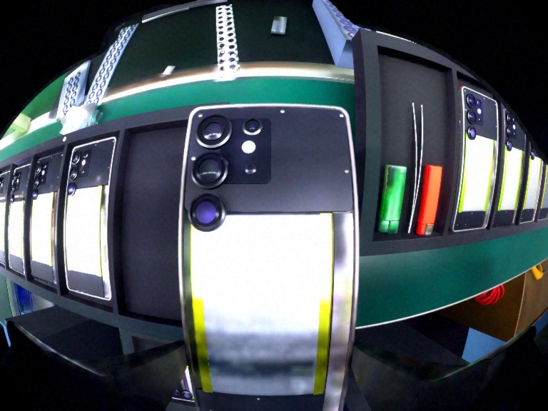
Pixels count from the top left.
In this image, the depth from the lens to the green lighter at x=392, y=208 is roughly 17.9 centimeters.
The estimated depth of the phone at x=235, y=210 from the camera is 8.8 centimeters.
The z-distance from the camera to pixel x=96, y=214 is 16.5 centimeters.
